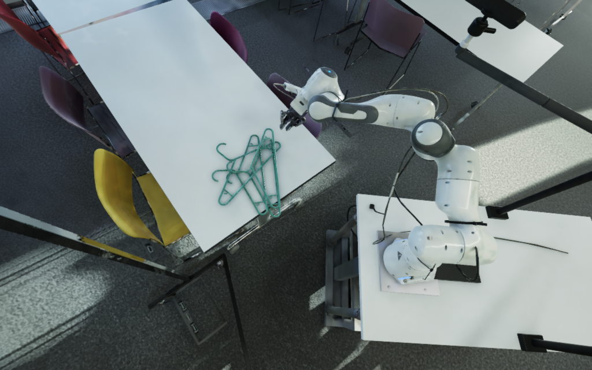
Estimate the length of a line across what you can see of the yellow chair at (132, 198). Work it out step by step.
True size: about 59.6 cm
Endpoints: (99, 148), (169, 253)
Size in pixels = sqrt((169 - 99)^2 + (253 - 148)^2) = 126 px
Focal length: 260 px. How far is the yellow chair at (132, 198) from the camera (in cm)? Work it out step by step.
Depth = focal length * true size / size in pixels = 260 * 59.6 / 126 = 123.0 cm
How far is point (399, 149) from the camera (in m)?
2.298
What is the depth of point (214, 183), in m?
1.176
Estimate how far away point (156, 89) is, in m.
1.357
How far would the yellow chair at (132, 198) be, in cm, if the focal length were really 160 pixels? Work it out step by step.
Depth = focal length * true size / size in pixels = 160 * 59.6 / 126 = 75.7 cm
